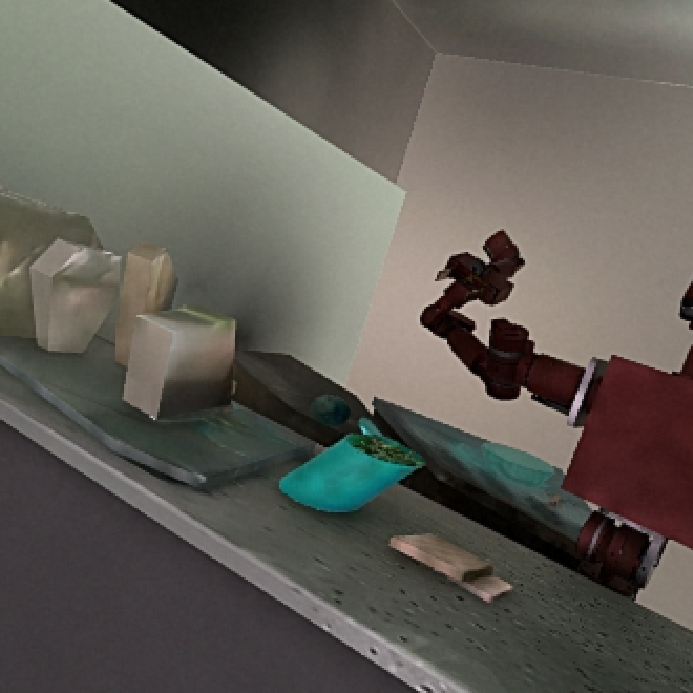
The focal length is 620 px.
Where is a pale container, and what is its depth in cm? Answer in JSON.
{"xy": [179, 343], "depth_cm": 105.5}
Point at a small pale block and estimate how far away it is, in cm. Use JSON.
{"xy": [72, 297], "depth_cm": 129.8}
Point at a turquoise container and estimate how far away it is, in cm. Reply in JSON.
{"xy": [328, 488], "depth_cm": 97.8}
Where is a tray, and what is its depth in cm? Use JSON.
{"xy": [213, 458], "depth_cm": 101.8}
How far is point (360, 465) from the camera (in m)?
0.955
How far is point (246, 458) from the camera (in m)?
1.070
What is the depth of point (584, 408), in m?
1.323
